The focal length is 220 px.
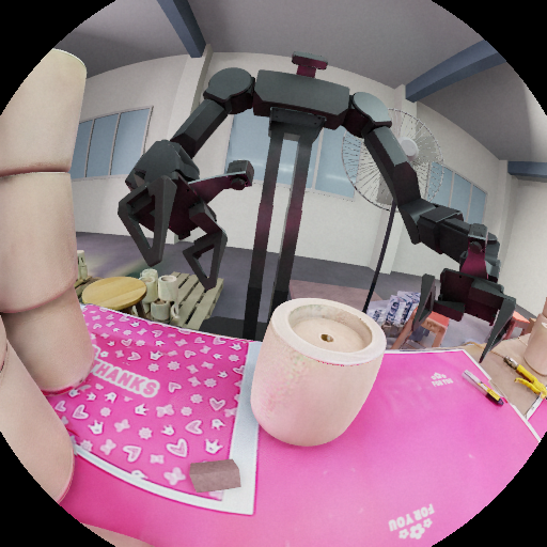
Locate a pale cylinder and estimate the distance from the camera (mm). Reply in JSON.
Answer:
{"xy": [326, 360], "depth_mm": 156}

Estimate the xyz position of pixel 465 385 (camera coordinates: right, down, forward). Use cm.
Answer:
(38.1, 22.2, 27.1)

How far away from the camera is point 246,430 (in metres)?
0.203

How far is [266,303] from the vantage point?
1.954 meters

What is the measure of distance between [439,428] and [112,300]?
0.953 m

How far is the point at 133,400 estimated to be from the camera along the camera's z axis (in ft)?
0.654

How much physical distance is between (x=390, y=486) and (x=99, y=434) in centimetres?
32.3

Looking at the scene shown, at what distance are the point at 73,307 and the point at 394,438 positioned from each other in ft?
1.437

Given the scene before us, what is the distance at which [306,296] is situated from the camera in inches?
79.97

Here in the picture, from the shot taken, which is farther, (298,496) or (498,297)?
(498,297)

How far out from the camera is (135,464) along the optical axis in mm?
124

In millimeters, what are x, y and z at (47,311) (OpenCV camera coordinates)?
(-243, 41, 140)

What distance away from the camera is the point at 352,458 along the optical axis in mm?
171

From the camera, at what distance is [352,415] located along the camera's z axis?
178 millimetres

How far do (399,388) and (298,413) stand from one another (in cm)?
22.7

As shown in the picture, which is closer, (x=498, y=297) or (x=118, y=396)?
(x=498, y=297)

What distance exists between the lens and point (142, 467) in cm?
12.5

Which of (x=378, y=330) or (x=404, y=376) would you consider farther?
(x=404, y=376)
